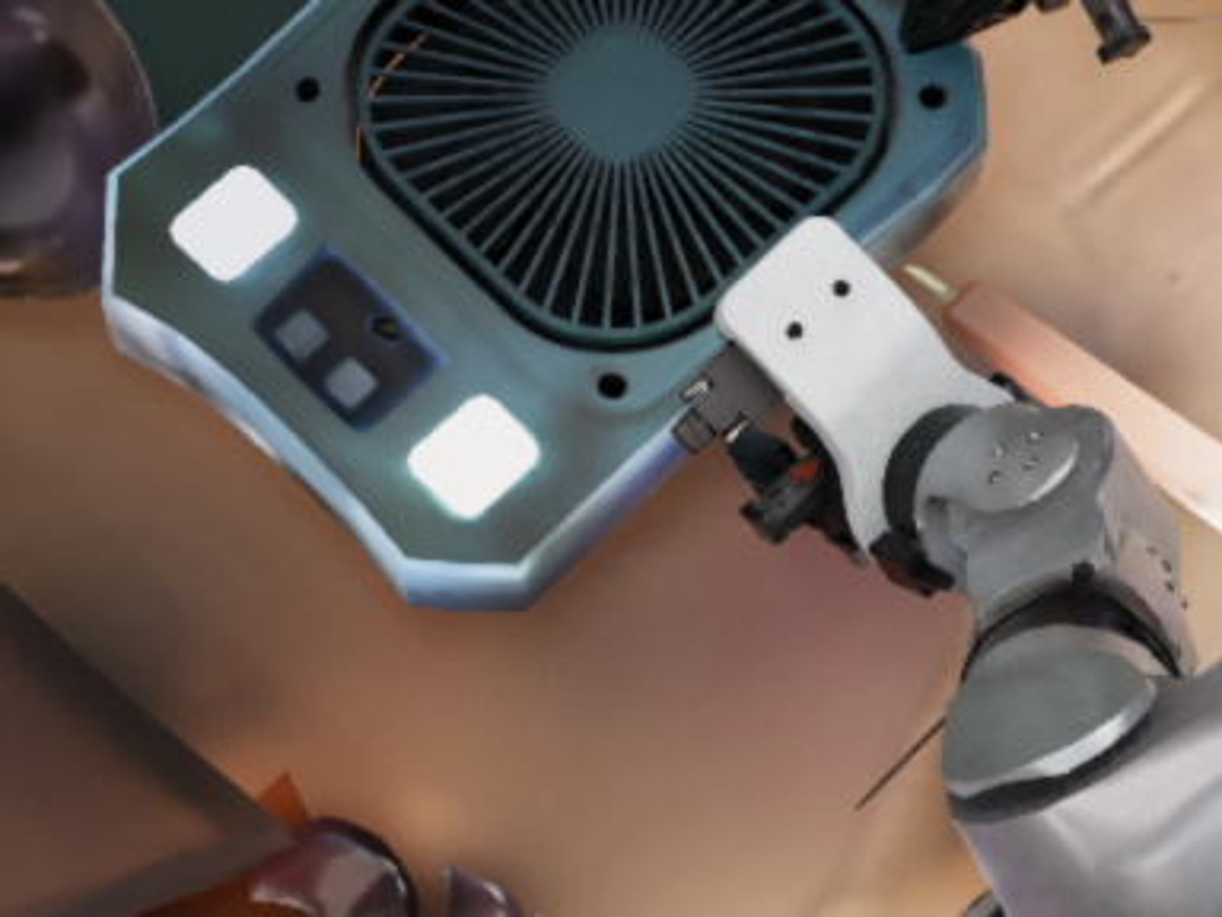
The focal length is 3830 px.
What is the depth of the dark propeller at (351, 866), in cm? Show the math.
Physical size ≈ 4.7 cm
Edges: (258, 866), (404, 866)
Apparent size = 404 − 258 = 146 px
Distance from the camera = focal length × physical size ÷ apparent size = 3830 × 4.7 ÷ 146 = 123.3 cm
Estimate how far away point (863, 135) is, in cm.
133.6
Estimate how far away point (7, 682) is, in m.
1.23
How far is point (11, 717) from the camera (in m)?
1.22
